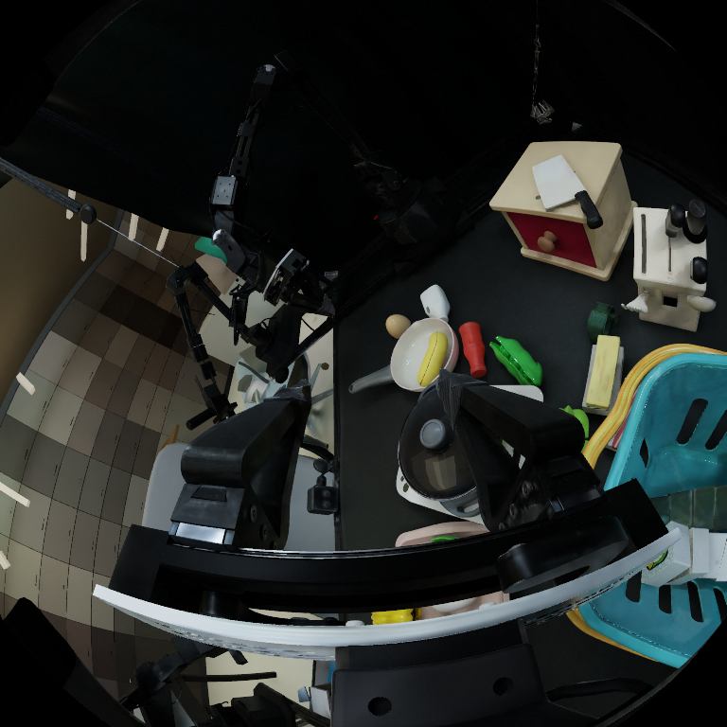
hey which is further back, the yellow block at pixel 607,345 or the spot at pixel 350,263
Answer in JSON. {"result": "spot at pixel 350,263"}
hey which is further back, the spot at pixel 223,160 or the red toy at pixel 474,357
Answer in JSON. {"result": "spot at pixel 223,160"}
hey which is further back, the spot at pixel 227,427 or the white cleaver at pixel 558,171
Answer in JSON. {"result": "white cleaver at pixel 558,171"}
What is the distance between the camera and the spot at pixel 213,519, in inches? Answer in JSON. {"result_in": 2.5}
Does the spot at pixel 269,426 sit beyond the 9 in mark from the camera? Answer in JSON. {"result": false}
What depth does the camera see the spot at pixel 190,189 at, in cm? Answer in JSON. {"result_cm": 57.5}
